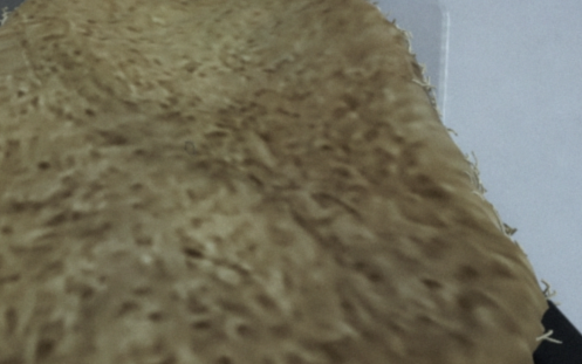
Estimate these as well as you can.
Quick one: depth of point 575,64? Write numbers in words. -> one hundred eighty-six millimetres
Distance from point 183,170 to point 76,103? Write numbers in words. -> twenty millimetres
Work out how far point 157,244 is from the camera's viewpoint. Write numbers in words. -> sixty-seven millimetres
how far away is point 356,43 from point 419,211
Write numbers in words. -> thirty-six millimetres
